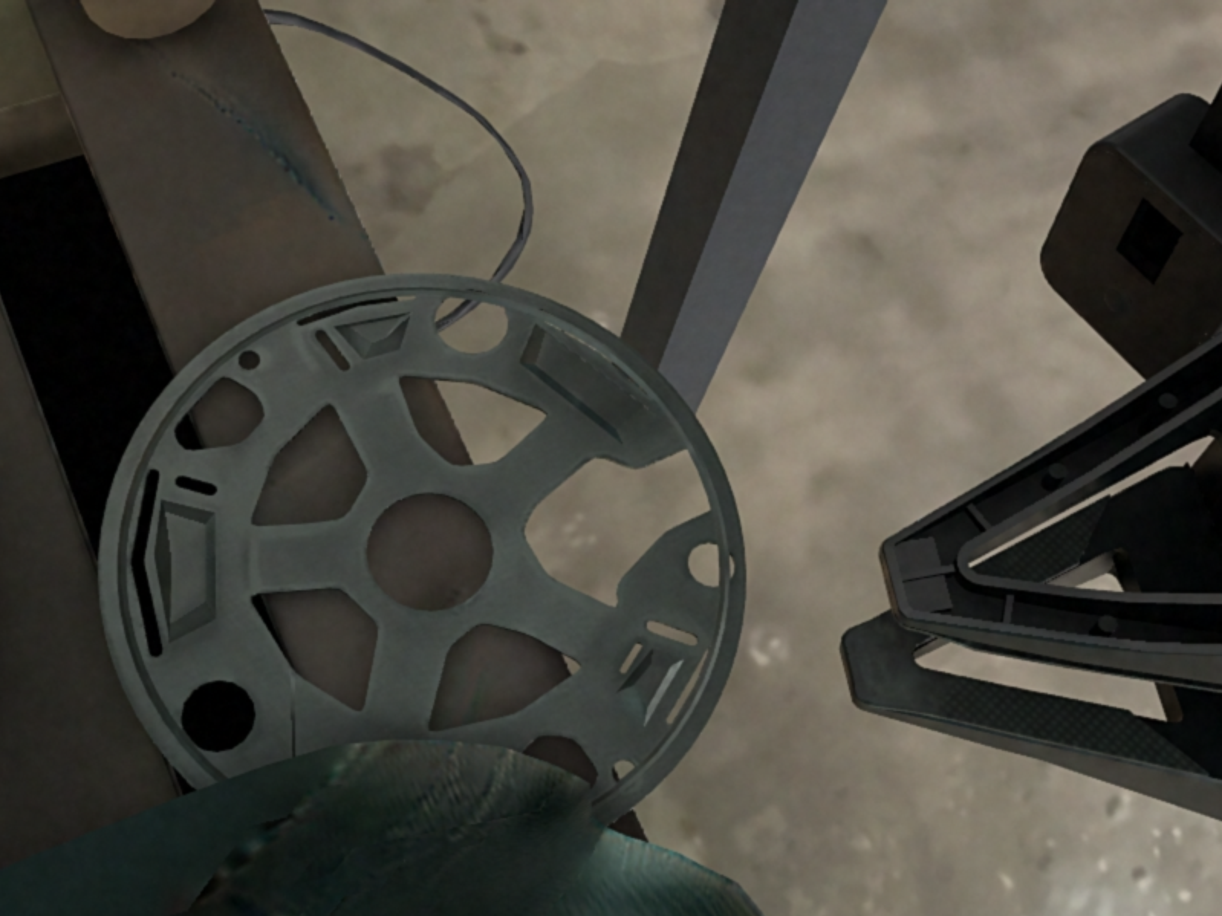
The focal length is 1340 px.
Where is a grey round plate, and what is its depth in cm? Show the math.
Pixel: (214, 636)
Edge pixels: (104, 512), (746, 570)
Apparent size = √((746 − 104)² + (570 − 512)²) = 645 px
Actual size ≈ 9.9 cm
Depth = focal length × actual size / apparent size = 1340 × 9.9 / 645 = 20.6 cm
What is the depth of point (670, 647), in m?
0.20
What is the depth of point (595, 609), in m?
0.20
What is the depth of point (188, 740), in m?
0.19
